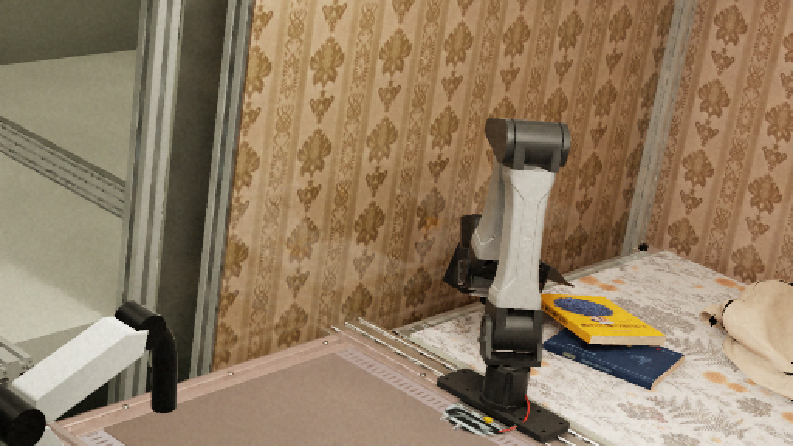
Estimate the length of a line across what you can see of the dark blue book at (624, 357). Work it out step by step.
Physical span ≈ 19.0 cm
Edges: (554, 334), (670, 373)
Span in the image = sqrt((670 - 554)^2 + (373 - 334)^2) = 122 px
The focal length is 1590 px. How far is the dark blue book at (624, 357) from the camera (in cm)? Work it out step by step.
Distance = focal length * physical span / span in the image = 1590 * 19.0 / 122 = 247.6 cm
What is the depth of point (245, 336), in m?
2.31
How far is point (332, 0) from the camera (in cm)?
218.9
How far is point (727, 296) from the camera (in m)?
2.78
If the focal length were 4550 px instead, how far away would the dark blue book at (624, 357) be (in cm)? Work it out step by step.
Distance = focal length * physical span / span in the image = 4550 * 19.0 / 122 = 708.6 cm
